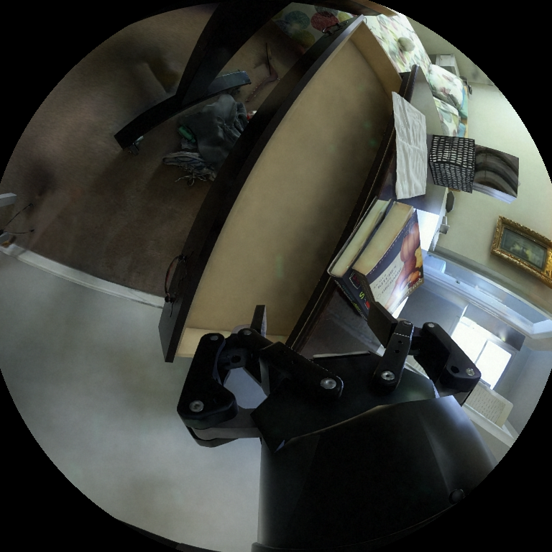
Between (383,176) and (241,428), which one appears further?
(383,176)

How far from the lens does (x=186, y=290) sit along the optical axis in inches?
8.30

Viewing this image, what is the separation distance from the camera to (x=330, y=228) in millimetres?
411

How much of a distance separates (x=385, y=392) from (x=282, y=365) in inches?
1.78

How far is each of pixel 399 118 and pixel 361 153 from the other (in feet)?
0.501

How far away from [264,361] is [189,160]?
0.826m

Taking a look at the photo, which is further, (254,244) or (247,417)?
(254,244)

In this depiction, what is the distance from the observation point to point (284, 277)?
38.9 centimetres

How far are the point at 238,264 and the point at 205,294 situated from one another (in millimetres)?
73

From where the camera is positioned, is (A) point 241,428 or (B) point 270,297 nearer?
(A) point 241,428

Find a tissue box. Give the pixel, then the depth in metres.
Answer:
[481, 182], 0.261 metres

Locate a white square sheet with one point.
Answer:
(412, 139)

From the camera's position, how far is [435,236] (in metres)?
0.985

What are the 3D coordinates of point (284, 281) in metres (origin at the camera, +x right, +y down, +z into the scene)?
(0.018, 0.011, 0.394)

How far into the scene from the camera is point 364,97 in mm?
311

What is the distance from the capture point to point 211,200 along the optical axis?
22.9 centimetres

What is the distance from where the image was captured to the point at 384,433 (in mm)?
29

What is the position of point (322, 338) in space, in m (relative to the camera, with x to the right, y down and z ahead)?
(0.081, 0.110, 0.333)

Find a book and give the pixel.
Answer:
[376,210]

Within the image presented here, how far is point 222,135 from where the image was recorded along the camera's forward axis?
63.6 cm
